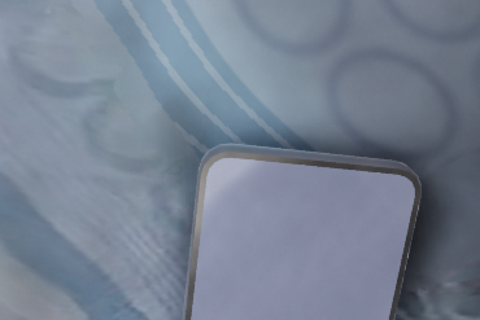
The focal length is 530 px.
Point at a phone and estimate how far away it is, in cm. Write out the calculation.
Pixel: (289, 264)
Opposite edges: (187, 274), (399, 296)
Apparent size = √((399 − 187)² + (296 − 274)²) = 213 px
Physical size ≈ 7.5 cm
Distance = focal length × physical size ÷ apparent size = 530 × 7.5 ÷ 213 = 18.7 cm
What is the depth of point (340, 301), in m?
0.186
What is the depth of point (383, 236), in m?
0.182
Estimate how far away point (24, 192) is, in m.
0.170
